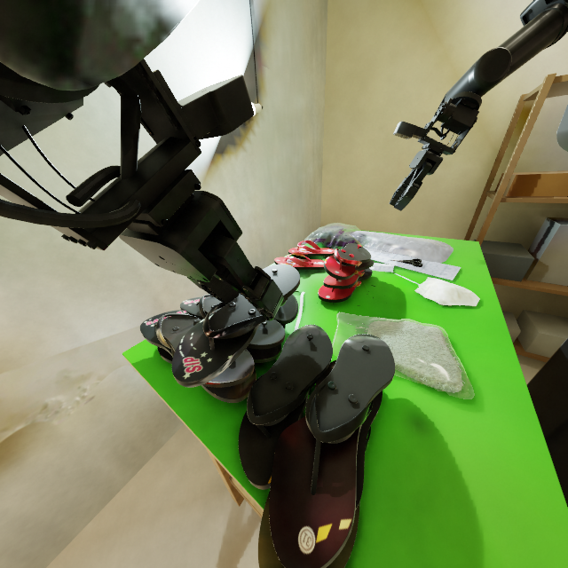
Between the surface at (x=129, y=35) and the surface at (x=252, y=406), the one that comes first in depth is the surface at (x=129, y=35).
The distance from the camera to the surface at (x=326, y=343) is 33 centimetres.
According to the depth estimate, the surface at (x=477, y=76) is 49 centimetres from the camera.
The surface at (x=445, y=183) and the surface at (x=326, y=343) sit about 163 centimetres from each other.
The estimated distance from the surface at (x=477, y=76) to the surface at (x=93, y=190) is 83 centimetres.
